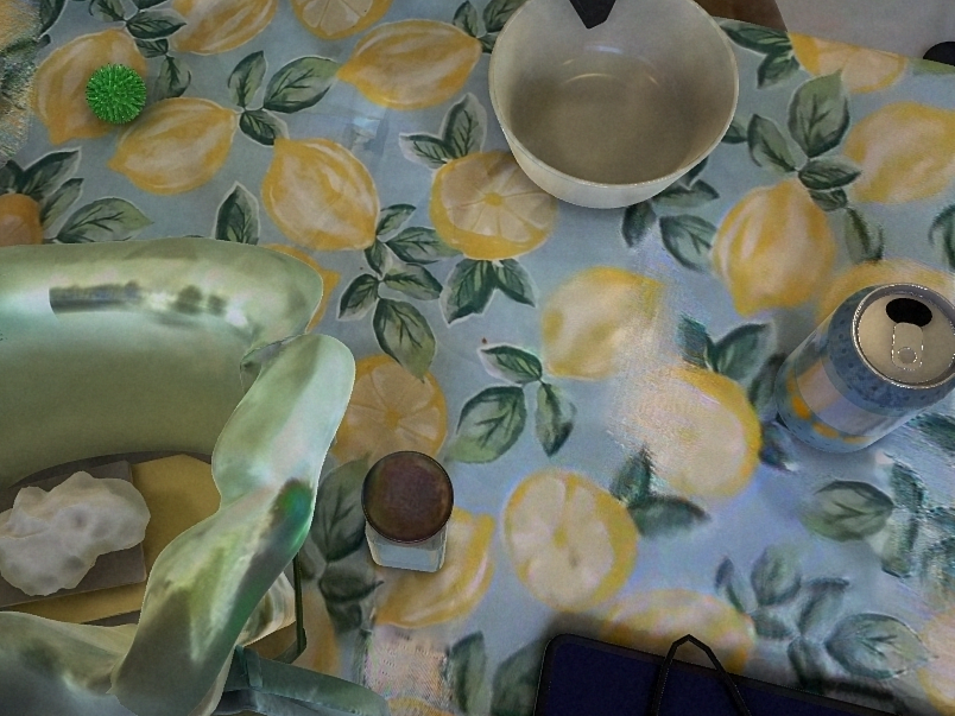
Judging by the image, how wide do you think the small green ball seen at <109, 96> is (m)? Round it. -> About 0.04 metres.
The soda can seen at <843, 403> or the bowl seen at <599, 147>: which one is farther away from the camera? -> The bowl.
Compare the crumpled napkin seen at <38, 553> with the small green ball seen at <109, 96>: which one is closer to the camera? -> The crumpled napkin.
